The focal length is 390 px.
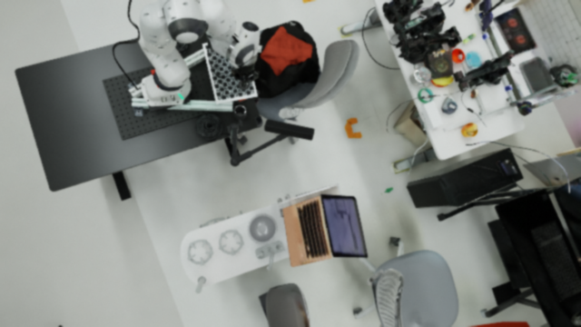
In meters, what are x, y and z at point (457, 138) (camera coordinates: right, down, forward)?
(0.953, -0.142, 2.212)

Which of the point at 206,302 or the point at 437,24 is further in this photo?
the point at 206,302

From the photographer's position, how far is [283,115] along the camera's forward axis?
2.06 meters

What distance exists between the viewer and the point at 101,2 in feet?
8.80

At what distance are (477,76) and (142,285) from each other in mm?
2371

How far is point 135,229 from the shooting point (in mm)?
2489

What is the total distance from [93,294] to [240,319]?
0.91 m

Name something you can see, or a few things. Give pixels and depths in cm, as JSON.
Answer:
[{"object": "office chair", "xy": [427, 272], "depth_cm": 226.3}, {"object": "laptop", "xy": [313, 249], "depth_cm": 178.6}, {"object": "red towel", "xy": [280, 54], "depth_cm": 202.3}, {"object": "computer", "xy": [451, 186], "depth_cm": 231.8}]

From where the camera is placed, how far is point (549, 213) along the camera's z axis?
2.18 m

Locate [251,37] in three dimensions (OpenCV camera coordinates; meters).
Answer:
(-0.155, -0.506, 1.563)

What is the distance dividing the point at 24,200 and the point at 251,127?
1.60 meters

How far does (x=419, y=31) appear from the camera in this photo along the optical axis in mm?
2240

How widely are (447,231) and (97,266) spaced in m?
2.37

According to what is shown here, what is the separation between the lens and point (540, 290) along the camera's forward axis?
2100mm

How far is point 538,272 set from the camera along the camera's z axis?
211.3cm

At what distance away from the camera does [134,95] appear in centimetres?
180.1

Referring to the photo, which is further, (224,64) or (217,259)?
(217,259)

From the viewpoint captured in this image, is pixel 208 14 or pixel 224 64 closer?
pixel 208 14
